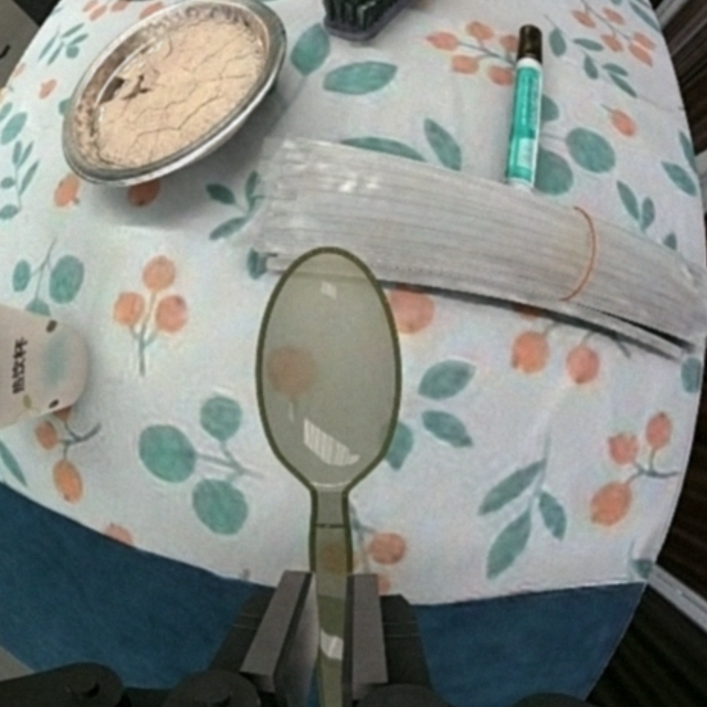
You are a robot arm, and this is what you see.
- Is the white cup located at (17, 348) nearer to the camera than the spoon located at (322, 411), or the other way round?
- the spoon
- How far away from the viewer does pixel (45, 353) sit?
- 14.3 cm
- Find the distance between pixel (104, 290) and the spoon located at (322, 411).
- 17.3 cm
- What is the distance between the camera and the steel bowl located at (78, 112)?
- 14.8 cm
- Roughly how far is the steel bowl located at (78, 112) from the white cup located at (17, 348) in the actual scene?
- 13.7 cm
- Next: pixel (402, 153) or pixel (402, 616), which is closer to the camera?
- pixel (402, 616)
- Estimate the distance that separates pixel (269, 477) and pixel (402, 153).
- 17.5 cm
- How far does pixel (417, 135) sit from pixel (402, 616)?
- 20.3 cm
